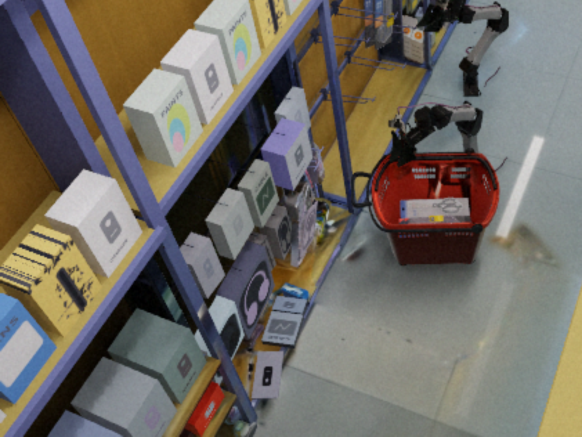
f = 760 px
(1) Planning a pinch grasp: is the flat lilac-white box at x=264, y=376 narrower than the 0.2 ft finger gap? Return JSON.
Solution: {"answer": false}
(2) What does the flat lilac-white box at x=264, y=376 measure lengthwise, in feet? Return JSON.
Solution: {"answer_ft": 0.6}
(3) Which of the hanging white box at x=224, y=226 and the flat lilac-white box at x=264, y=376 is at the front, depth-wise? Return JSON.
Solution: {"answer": "hanging white box"}
